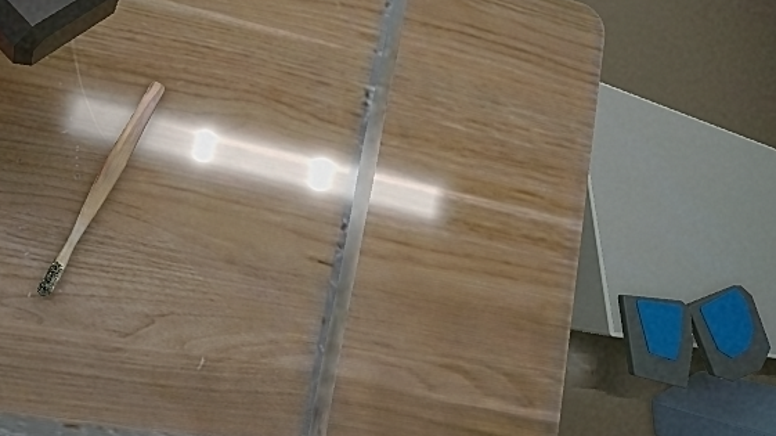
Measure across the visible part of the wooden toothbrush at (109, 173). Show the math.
Physical span ≈ 18.8 cm
Endpoints: (44, 296), (158, 83)
Span in the image = √((158 - 44)² + (296 - 83)²) = 242 px
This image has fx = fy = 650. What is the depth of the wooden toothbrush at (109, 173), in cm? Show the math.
Distance = focal length × physical span / span in the image = 650 × 18.8 / 242 = 50.5 cm
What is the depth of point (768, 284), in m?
1.33
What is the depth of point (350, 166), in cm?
57.3
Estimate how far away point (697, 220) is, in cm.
132.3
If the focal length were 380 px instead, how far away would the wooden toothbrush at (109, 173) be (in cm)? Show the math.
Distance = focal length × physical span / span in the image = 380 × 18.8 / 242 = 29.5 cm
